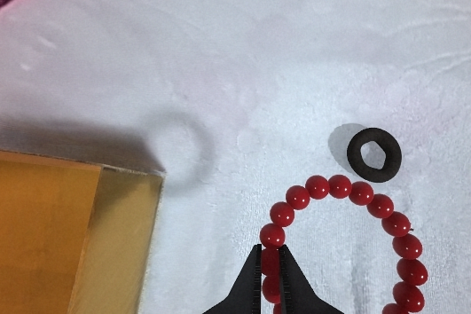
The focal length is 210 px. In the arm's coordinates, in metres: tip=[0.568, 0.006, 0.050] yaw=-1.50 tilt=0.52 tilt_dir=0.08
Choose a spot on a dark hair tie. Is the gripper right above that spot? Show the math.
Dark hair tie: at (355, 143)
Spot straight below the gripper: (268, 226)
Gap right in the image ≈ 0.074 m
Gap up in the image ≈ 0.069 m
Image right, in the arm's axes = (cos(yaw), sin(yaw)) = (cos(-1.50), sin(-1.50)) = (0.071, -0.997)
Image up, in the arm's axes = (-sin(yaw), cos(yaw)) = (0.997, 0.071)
Move = gap right × image right + gap up × image up = 0.074 × (0.071, -0.997) + 0.069 × (0.997, 0.071) = (0.074, -0.069) m
Target = tip + move = (0.568, 0.006) + (0.074, -0.069) = (0.642, -0.063) m
Distance to move = √(0.074² + (-0.069)²) = 0.101 m
Lined up (within 0.02 m)? 0.101 ≥ 0.02, so no
